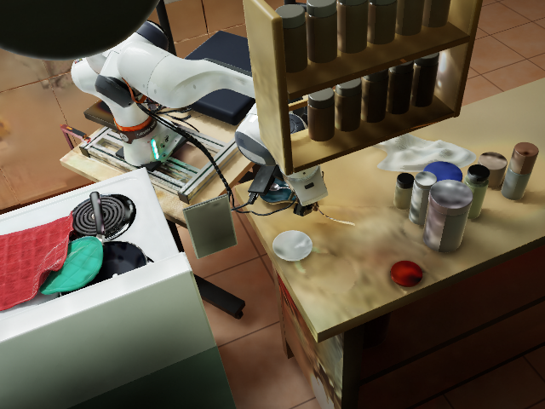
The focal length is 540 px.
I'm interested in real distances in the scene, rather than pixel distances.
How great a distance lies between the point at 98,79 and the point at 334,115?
689mm

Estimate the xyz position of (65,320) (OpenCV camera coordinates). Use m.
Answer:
(-0.368, 0.206, 0.964)

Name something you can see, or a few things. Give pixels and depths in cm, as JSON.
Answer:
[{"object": "green quilted cloth", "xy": [75, 276], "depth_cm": 127.3}, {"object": "red lid", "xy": [410, 273], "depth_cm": 125.7}, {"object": "silver-grey cylindrical container", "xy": [450, 209], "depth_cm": 119.5}, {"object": "small white dish", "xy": [301, 243], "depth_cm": 135.4}, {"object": "red cloth", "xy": [26, 268], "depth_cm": 136.8}, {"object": "tall slim cylinder", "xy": [514, 175], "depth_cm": 135.0}]

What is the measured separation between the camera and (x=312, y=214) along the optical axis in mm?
1426

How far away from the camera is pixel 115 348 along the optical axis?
1.072 meters

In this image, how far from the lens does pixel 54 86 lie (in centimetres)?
241.2

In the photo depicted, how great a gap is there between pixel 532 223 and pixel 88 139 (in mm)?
1438

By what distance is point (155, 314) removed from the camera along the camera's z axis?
1054mm

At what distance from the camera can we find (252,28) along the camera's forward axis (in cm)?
72.6

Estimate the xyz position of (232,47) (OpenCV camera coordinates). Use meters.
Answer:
(-0.158, -0.627, 2.165)

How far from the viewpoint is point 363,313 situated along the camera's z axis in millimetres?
1205

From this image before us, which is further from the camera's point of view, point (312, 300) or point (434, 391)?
point (434, 391)

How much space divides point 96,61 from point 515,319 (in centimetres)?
167.0

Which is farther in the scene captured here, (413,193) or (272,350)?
(272,350)

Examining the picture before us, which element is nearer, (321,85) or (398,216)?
(321,85)

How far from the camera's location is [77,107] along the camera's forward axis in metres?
2.519

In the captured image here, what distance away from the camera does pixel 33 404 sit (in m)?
1.081

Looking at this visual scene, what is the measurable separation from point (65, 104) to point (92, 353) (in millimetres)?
1724
